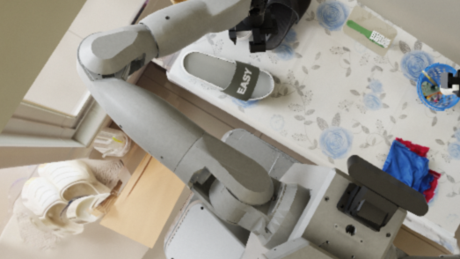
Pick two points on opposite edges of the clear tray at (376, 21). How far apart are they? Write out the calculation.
Actual span ≈ 17.6 cm
Edge pixels: (348, 15), (395, 44)
Span in the image = sqrt((395 - 348)^2 + (44 - 15)^2) = 55 px
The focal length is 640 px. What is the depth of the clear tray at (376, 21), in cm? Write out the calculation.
Depth = focal length * actual span / span in the image = 640 * 17.6 / 55 = 204.8 cm
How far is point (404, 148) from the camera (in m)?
2.018
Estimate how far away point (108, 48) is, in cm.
139.4
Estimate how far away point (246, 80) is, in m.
1.898
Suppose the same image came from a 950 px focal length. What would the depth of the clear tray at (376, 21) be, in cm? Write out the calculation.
Depth = focal length * actual span / span in the image = 950 * 17.6 / 55 = 304.0 cm
